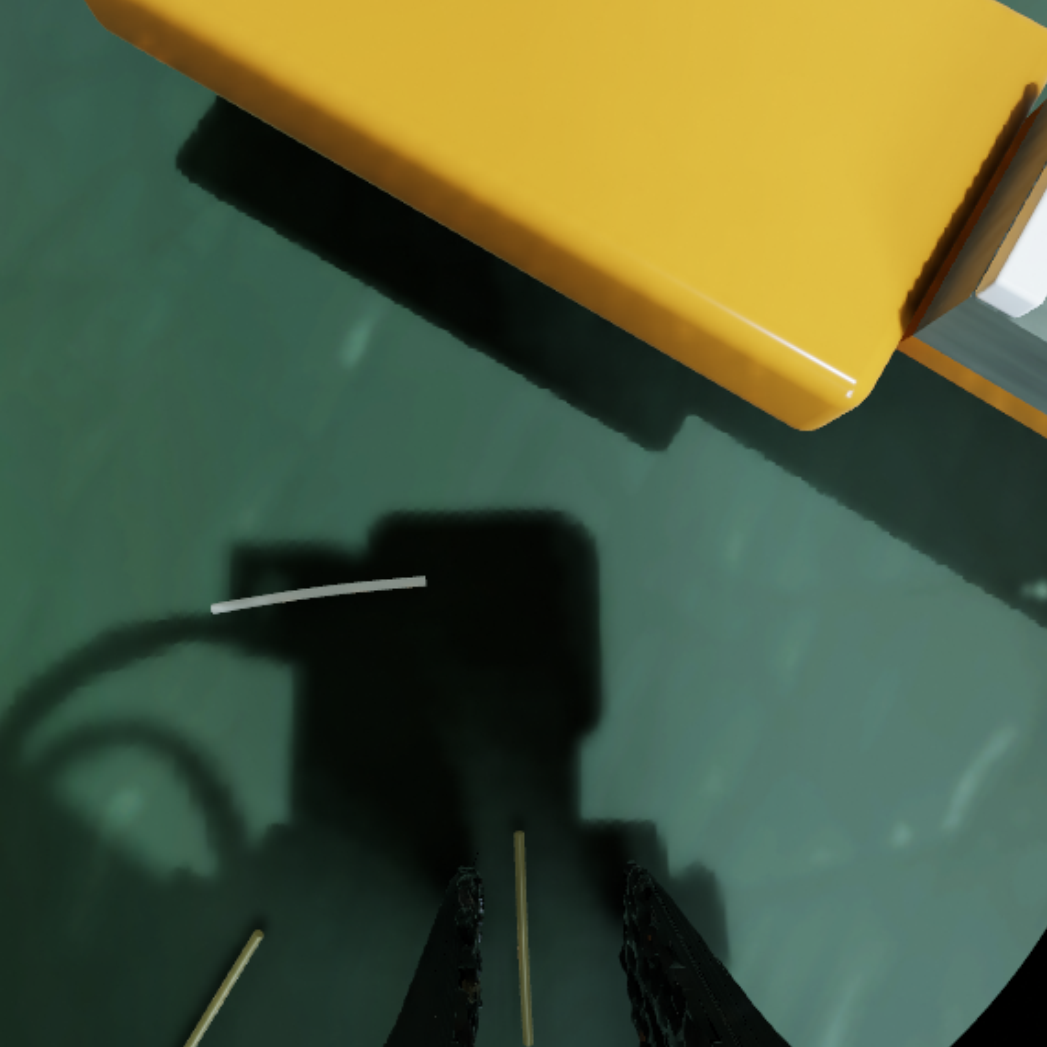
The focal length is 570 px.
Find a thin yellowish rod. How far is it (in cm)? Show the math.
Pixel: (521, 948)
Endpoints: (518, 831), (528, 1046)
Apparent size = √((528 - 518)² + (1046 - 831)²) = 215 px
Physical size ≈ 3.8 cm
Depth = focal length · physical size / apparent size = 570 · 3.8 / 215 = 10.1 cm
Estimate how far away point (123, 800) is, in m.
0.11
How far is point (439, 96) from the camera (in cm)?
6.7
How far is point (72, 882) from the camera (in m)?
0.11
